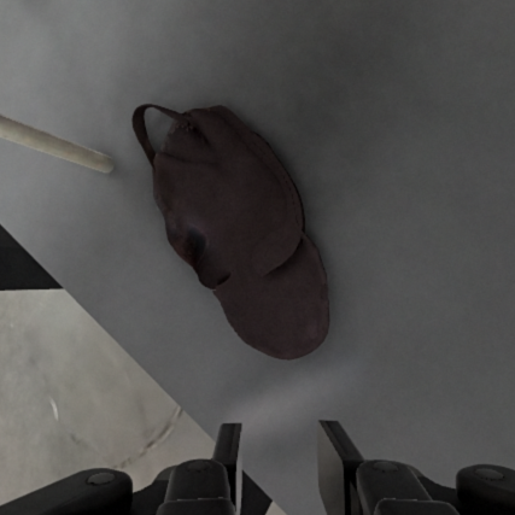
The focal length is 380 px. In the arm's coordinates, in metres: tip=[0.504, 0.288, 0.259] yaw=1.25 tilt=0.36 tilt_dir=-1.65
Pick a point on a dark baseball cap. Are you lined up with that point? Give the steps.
Dark baseball cap: pixel (238, 183)
Spot straight below the gripper: (355, 338)
Offset right in the picture: about -0.112 m
Offset up in the picture: about 0.154 m
Picture right, in the arm's axes = (cos(yaw), sin(yaw)) = (cos(1.25), sin(1.25)) = (0.315, 0.949)
Picture up, in the arm's axes = (-sin(yaw), cos(yaw)) = (-0.949, 0.315)
Move = offset right * picture right + offset up * picture up = -0.112 * (0.315, 0.949) + 0.154 * (-0.949, 0.315) = (-0.181, -0.058) m
New position = tip + move = (0.504, 0.288) + (-0.181, -0.058) = (0.323, 0.230) m
Length of the move = sqrt((-0.181)^2 + (-0.058)^2) = 0.190 m
Lined up (within 0.02 m)? 0.190 >= 0.02, so no
